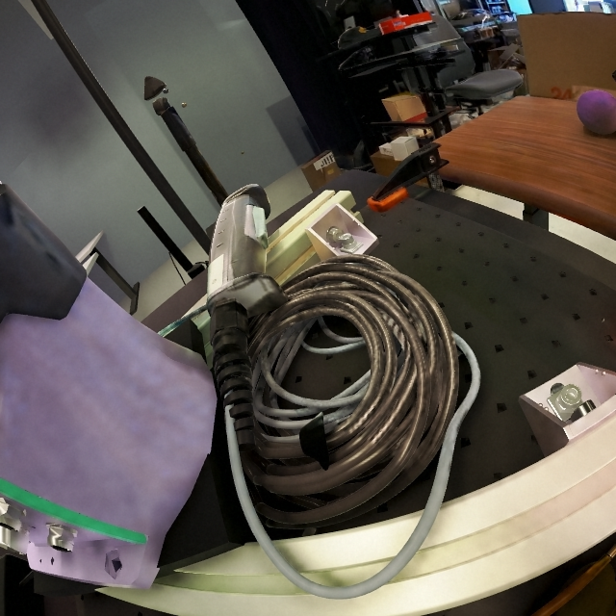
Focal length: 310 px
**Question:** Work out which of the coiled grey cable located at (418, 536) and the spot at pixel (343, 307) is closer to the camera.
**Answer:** coiled grey cable located at (418, 536)

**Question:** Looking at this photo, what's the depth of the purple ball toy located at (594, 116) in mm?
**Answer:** 214

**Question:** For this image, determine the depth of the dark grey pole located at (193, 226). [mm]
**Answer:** 502

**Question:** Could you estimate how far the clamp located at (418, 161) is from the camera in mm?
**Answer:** 295

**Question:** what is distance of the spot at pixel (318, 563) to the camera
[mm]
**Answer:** 88

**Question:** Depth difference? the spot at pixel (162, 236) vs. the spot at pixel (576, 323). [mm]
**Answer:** 274

